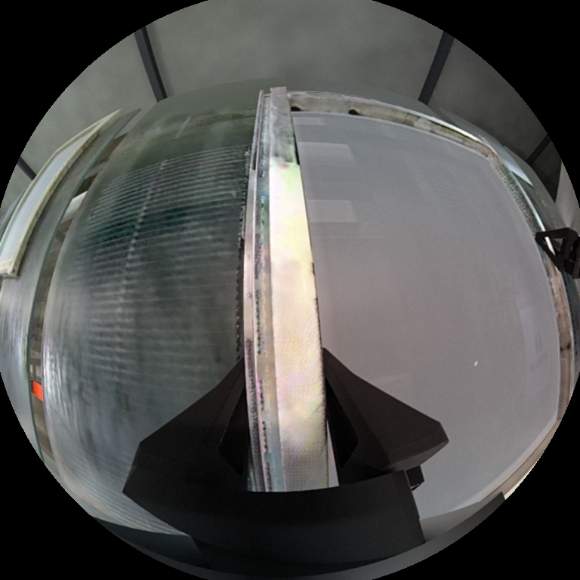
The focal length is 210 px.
In this image, which is closer: the spot at (190,455) or the spot at (260,281)? Answer in JSON.
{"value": "spot at (190,455)"}
Give me the depth of the spot at (273,115). Measure in centimeters. Answer in JSON.
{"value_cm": 16.4}
Compute the depth of the spot at (306,376) in camera coordinates. Measure in centimeters. Answer in JSON.
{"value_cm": 9.3}
Tell me the distance between the spot at (300,433) and the spot at (190,455). Measure in centimeters. Answer in JSON.
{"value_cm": 6.3}
So how far away from us is the spot at (300,433) in this picture (centimeters)? Answer in JSON.
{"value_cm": 8.4}
How far would I have to move to get from the spot at (306,376) to the spot at (260,281) in a straight line (centimeters)? Answer in JSON.
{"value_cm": 5.9}
